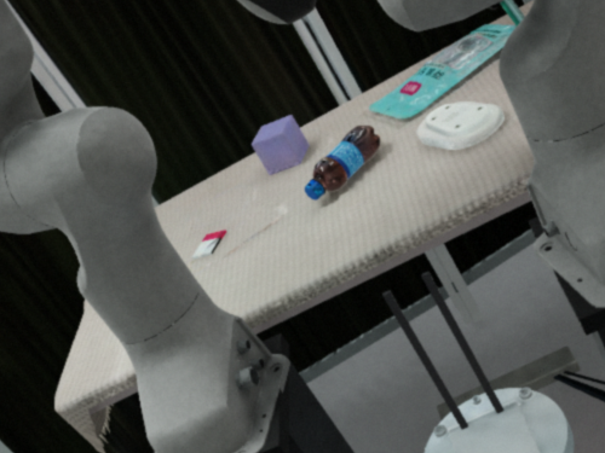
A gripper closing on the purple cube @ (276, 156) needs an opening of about 0.09 m.
